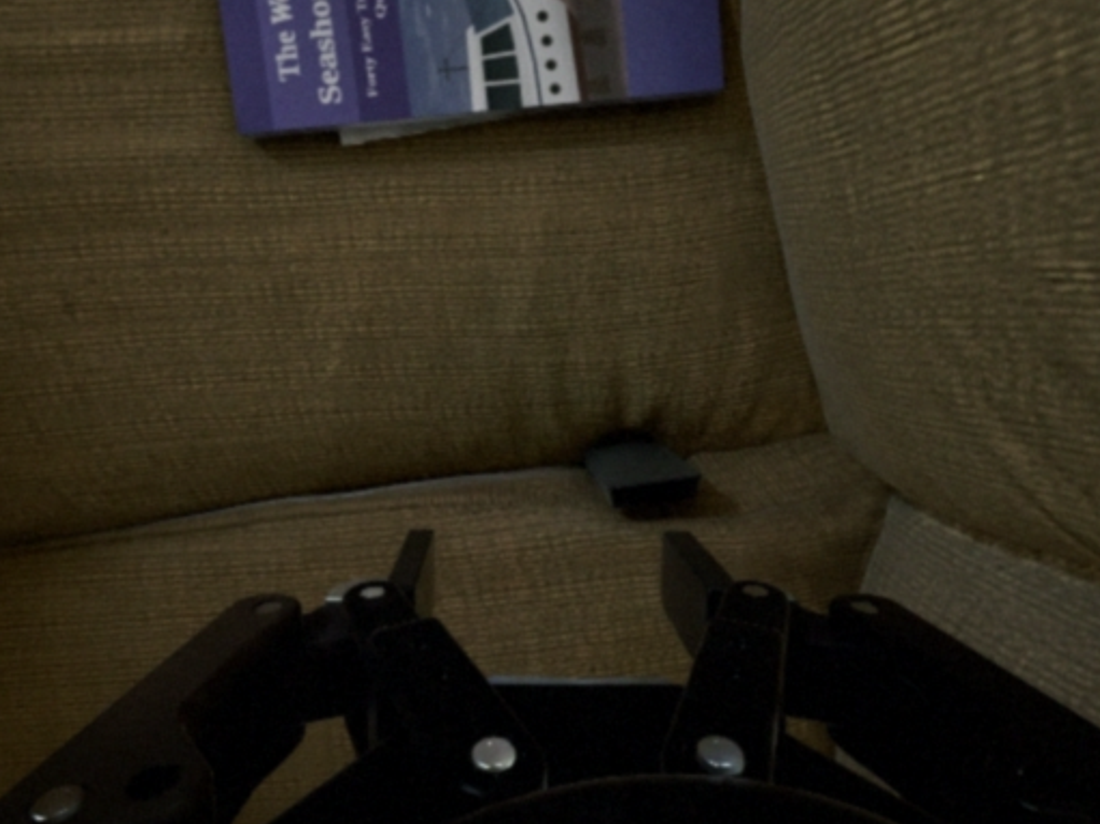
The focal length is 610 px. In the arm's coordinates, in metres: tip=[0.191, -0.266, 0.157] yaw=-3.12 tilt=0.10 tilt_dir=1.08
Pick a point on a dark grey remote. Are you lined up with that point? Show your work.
Dark grey remote: pixel (629, 482)
Where the gripper would land: (541, 414)
Gap right in the picture ≈ 0.043 m
Gap up in the picture ≈ -0.023 m
Picture right, in the arm's axes = (cos(yaw), sin(yaw)) = (cos(-3.12), sin(-3.12)) = (-1.000, -0.022)
Picture up, in the arm's axes = (-sin(yaw), cos(yaw)) = (0.022, -1.000)
Move = gap right × picture right + gap up × picture up = 0.043 × (-1.000, -0.022) + (-0.023) × (0.022, -1.000) = (-0.044, 0.022) m
Goal = tip + move = (0.191, -0.266) + (-0.044, 0.022) = (0.147, -0.244) m
Length of the move = √((-0.044)² + 0.022²) = 0.049 m
Lined up (within 0.02 m)? 0.049 ≥ 0.02, so no
